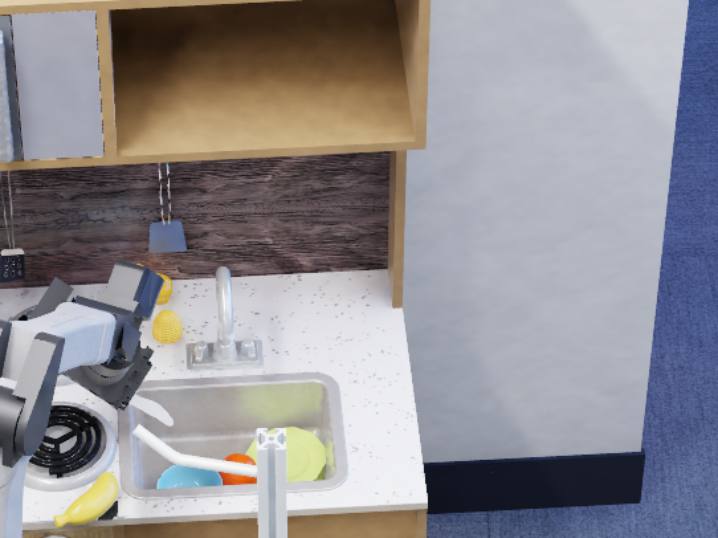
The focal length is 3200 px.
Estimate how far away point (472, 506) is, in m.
4.424
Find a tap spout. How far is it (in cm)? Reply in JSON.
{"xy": [224, 297], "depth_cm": 370.0}
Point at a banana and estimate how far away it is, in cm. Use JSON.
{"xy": [76, 512], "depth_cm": 366.6}
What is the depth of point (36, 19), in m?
3.335
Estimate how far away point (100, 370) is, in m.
3.566
